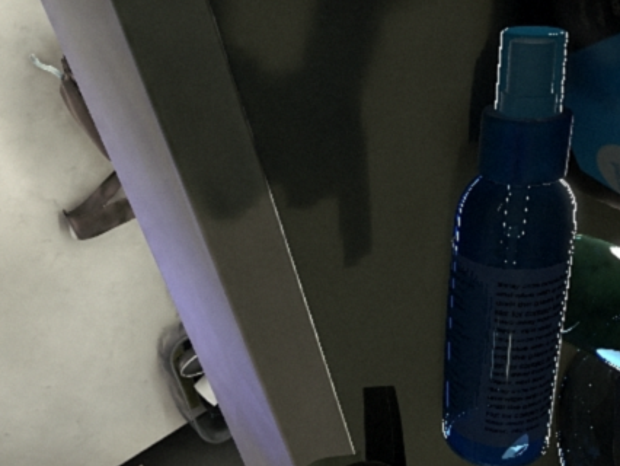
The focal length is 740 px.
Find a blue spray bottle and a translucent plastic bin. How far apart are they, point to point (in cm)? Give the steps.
Blue spray bottle: at (485, 391), depth ~ 20.6 cm
Translucent plastic bin: at (165, 345), depth ~ 76.9 cm
Gap in the image plane ~ 24.7 cm
Depth gap = 76.9 - 20.6 = 56.3 cm
Distance = sqrt(gap in the image plane**2 + depth gap**2) = sqrt(24.7**2 + 56.3**2) = 61.5 cm
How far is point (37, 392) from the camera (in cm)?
72.8
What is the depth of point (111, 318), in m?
0.751
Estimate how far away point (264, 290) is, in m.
0.180
